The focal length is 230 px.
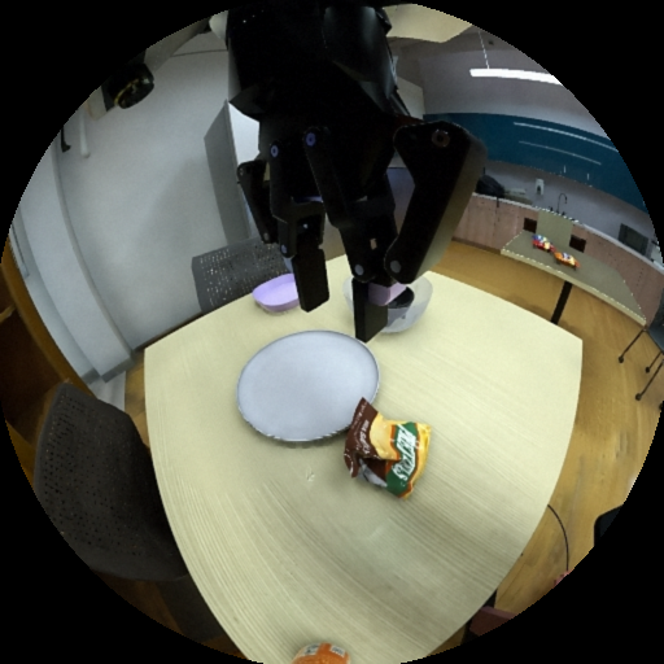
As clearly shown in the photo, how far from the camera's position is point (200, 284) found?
80.3cm

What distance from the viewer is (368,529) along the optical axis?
209 millimetres

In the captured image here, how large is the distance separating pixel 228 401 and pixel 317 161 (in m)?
0.422

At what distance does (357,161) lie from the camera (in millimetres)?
68

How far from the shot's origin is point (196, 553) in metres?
0.174

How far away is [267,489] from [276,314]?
1.463 ft

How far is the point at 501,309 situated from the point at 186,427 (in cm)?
78.8

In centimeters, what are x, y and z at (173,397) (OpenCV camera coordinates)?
(-34.3, 14.1, 41.0)

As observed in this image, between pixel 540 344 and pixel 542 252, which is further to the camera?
pixel 542 252

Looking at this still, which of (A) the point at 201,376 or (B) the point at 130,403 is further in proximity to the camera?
(B) the point at 130,403

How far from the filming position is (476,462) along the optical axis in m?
0.249

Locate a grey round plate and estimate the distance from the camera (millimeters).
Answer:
(284, 378), 424 millimeters

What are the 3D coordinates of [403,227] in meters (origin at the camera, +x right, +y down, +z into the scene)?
(0.023, -0.034, 0.068)

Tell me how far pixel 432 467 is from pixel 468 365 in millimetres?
220

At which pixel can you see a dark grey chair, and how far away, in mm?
(131, 476), 331 mm

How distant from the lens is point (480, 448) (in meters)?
0.264

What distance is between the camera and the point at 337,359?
0.449 metres

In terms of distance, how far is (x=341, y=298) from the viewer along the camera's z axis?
2.099 feet

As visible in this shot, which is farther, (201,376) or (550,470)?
(201,376)
